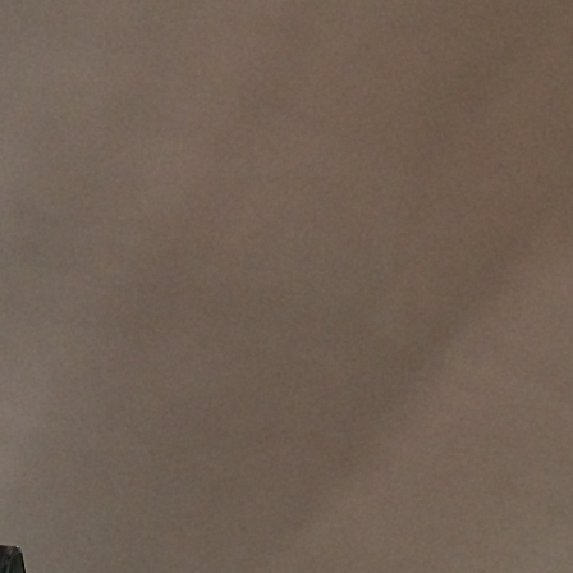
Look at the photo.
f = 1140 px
What is the distance between the camera and the surface at column 342, row 175 in inches?
12.3
Depth difference? the surface at column 481, row 490 vs. the surface at column 47, row 349. Use inches.
2.4
Determine whether the surface at column 546, row 476 is positioned at a distance of less than 30 inches from the camera. Answer yes or no.
yes
Distance, the surface at column 342, row 175 to the surface at column 77, row 296 in inches?
3.7
What's the straight distance from the surface at column 47, row 349 over to the surface at column 481, row 490 in inches?
6.8
